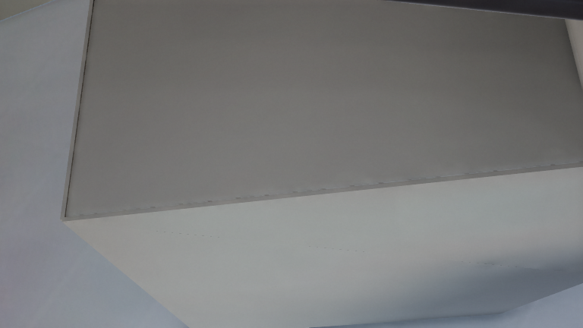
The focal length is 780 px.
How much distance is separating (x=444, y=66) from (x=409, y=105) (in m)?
0.035

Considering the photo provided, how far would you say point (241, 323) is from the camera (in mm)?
729

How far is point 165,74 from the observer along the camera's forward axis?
0.538 metres

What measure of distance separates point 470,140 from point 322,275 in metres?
0.187

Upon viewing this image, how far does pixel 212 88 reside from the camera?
524 mm

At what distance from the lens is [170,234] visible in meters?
0.519

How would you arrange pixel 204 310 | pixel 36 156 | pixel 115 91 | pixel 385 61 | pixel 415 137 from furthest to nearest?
pixel 36 156, pixel 204 310, pixel 115 91, pixel 385 61, pixel 415 137

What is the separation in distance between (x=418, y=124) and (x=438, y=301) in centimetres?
24.0

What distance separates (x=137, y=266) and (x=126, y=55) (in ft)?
0.513

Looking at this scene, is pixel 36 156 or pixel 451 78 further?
pixel 36 156

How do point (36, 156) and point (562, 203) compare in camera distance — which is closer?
point (562, 203)

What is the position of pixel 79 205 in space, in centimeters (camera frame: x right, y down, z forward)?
(-13.7, 2.7, 50.1)

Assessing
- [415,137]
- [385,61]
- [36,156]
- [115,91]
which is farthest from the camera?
[36,156]

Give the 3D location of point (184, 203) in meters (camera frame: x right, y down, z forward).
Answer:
(-0.067, 0.025, 0.486)

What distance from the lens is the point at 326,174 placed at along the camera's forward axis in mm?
474

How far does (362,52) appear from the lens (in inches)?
20.17

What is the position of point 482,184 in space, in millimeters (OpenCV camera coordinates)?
(113, 12, 460)

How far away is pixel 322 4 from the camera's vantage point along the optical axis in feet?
1.767

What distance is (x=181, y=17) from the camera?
1.840 ft

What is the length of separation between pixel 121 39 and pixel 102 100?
52 millimetres

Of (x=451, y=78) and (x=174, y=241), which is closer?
(x=451, y=78)

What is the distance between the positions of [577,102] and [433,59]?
9.2 centimetres

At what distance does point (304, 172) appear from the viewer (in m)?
0.478
